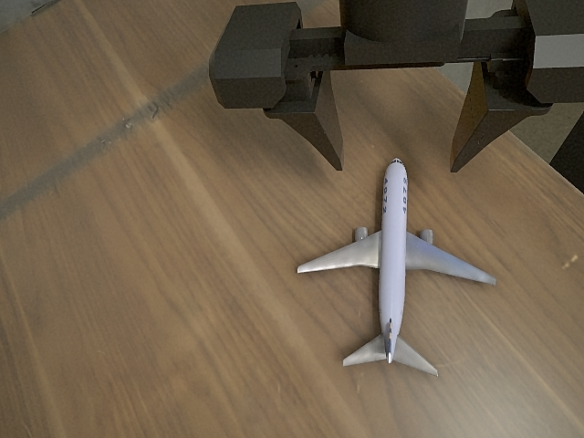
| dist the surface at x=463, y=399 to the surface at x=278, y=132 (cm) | 23.9 |
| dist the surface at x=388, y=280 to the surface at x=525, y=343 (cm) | 9.2 |
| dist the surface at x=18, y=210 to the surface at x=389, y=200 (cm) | 32.4 |
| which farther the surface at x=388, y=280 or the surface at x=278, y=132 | surface at x=278, y=132 |
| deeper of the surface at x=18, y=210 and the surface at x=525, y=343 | surface at x=18, y=210 |
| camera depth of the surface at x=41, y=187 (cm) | 40.1 |
